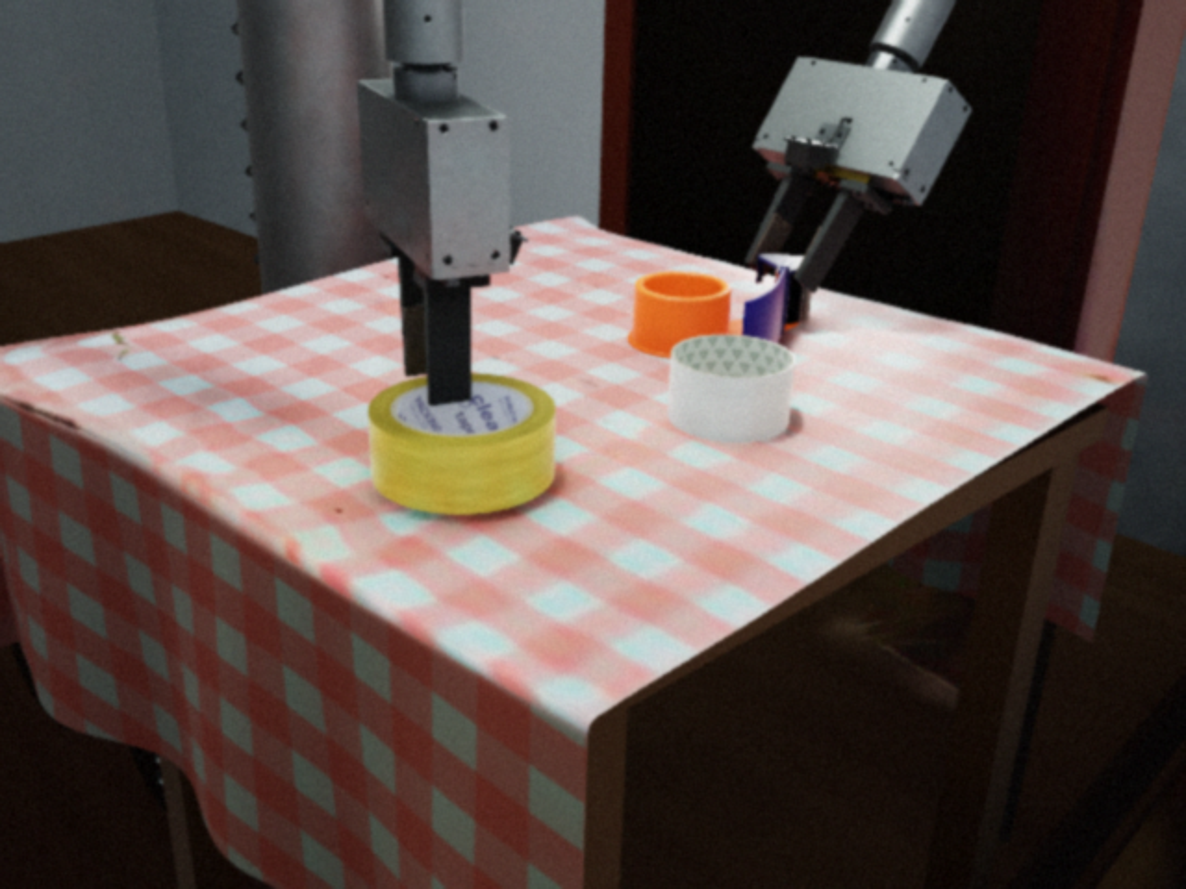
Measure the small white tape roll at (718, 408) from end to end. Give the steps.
True size ≈ 7.8 cm
Edge pixels: (669, 385), (790, 392)
Size in pixels = √((790 − 669)² + (392 − 385)²) = 121 px
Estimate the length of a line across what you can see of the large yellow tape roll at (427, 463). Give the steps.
True size ≈ 10.5 cm
Edge pixels: (370, 449), (555, 438)
Size in pixels = √((555 − 370)² + (449 − 438)²) = 185 px
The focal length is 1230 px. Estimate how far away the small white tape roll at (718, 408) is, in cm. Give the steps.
Depth = focal length × true size ÷ size in pixels = 1230 × 7.8 ÷ 121 = 79.3 cm
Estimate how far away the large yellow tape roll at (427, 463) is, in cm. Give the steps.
Depth = focal length × true size ÷ size in pixels = 1230 × 10.5 ÷ 185 = 69.8 cm
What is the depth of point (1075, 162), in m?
1.240
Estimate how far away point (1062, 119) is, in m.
1.373
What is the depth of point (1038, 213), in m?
1.480
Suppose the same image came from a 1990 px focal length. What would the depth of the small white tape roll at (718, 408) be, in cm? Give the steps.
Depth = focal length × true size ÷ size in pixels = 1990 × 7.8 ÷ 121 = 128.3 cm
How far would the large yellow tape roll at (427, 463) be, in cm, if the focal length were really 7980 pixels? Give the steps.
Depth = focal length × true size ÷ size in pixels = 7980 × 10.5 ÷ 185 = 452.9 cm
